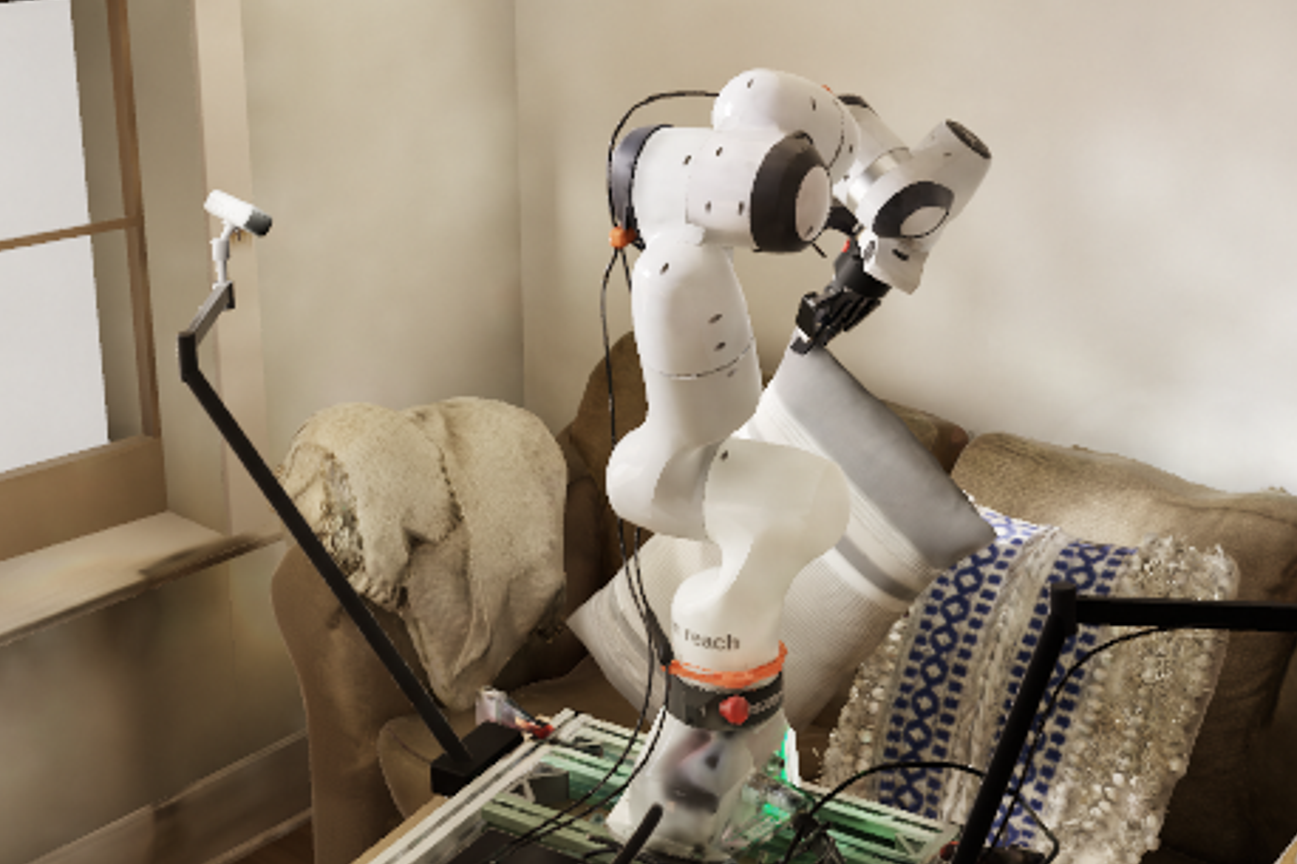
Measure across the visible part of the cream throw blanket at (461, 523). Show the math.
True span ~ 47.4 cm
Edges: (369, 402), (551, 639)
Span in pixels = sqrt((551 - 369)**2 + (639 - 402)**2) = 299 px
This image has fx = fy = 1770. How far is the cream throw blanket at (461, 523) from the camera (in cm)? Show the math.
Depth = focal length * true span / span in pixels = 1770 * 47.4 / 299 = 280.6 cm
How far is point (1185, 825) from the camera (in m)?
2.300
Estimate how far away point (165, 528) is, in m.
3.097
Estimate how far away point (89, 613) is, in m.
2.875
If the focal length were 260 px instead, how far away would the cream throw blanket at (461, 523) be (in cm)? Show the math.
Depth = focal length * true span / span in pixels = 260 * 47.4 / 299 = 41.2 cm
